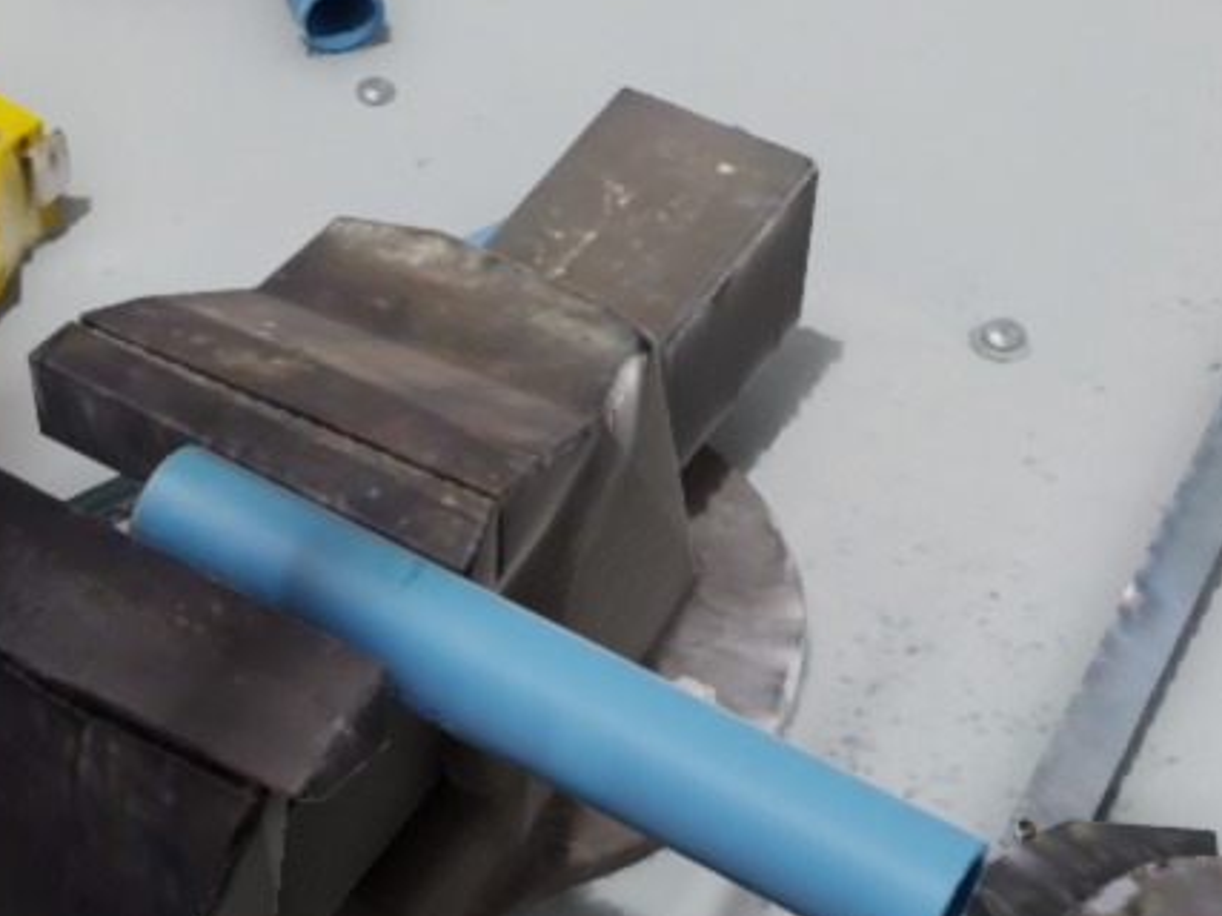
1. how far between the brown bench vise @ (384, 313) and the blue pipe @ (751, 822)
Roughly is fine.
Somewhere around 13 cm.
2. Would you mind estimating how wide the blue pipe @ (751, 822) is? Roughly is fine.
Best guess: 2 cm.
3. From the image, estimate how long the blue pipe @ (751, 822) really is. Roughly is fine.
About 13 cm, I think.
